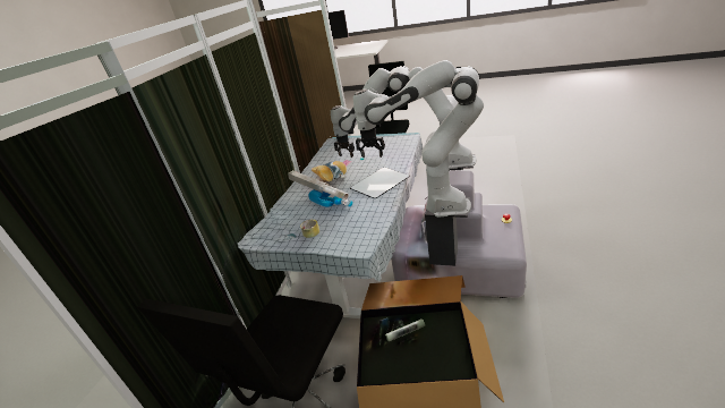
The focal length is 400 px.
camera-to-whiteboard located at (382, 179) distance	2.39 m
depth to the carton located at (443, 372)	1.63 m
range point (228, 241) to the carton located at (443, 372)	1.20 m
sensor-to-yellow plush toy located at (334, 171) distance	2.50 m
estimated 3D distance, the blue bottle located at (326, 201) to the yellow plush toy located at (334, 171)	0.36 m
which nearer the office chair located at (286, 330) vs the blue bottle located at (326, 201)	The office chair
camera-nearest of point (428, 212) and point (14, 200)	Point (14, 200)
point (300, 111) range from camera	3.15 m
